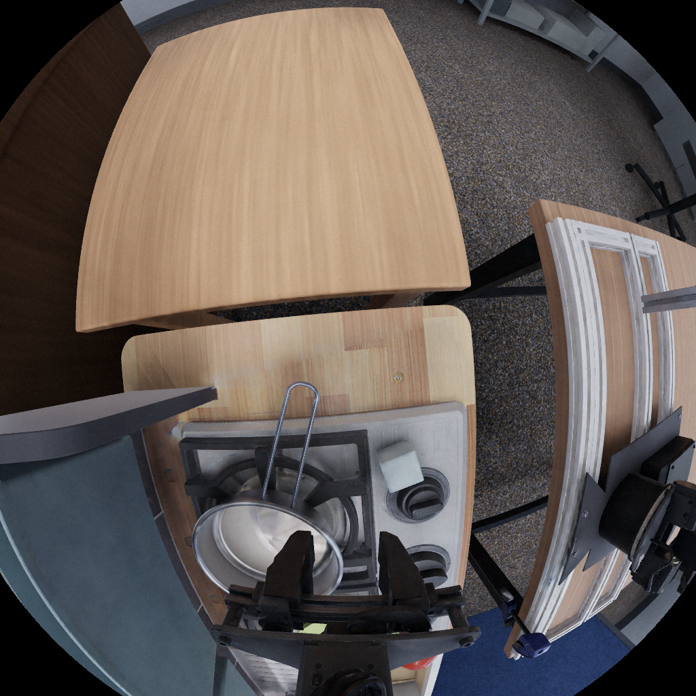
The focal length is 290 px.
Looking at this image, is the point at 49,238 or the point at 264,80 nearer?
the point at 49,238

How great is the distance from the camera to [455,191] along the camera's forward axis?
750 mm

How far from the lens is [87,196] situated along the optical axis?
0.739ft

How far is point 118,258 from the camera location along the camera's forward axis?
220mm

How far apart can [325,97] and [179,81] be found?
233 mm

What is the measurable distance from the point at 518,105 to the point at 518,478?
4.939ft

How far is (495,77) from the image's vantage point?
774mm

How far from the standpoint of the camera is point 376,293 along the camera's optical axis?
9.65 inches

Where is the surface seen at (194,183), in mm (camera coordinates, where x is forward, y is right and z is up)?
(225, -154, 165)

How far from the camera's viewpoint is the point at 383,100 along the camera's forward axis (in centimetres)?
23.3

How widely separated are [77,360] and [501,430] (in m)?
0.96

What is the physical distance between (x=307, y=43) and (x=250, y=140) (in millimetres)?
215

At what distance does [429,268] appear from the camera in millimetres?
232

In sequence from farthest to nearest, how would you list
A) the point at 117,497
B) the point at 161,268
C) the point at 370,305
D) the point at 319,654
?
1. the point at 370,305
2. the point at 161,268
3. the point at 117,497
4. the point at 319,654

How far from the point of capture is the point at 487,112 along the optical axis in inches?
30.09

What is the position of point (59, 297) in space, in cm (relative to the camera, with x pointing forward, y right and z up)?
(20.4, -33.0, 5.8)

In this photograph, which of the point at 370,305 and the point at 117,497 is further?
the point at 370,305
